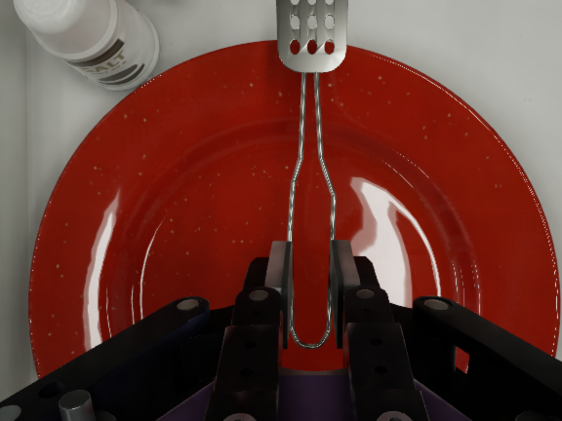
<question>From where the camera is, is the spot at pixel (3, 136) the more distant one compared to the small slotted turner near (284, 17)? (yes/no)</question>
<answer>Yes.</answer>
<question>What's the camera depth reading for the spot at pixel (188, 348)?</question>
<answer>5.2 inches.</answer>
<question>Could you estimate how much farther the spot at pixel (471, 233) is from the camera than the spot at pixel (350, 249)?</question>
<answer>3.0 inches.</answer>
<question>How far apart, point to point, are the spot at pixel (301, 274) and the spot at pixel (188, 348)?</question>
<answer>5.3 inches.</answer>
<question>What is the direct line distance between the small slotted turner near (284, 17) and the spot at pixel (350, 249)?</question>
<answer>3.5 inches.</answer>
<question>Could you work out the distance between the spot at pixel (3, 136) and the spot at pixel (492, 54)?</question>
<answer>9.8 inches.</answer>
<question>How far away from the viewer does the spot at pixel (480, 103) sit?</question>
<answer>10.1 inches.</answer>
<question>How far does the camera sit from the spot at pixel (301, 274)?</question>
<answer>10.3 inches.</answer>
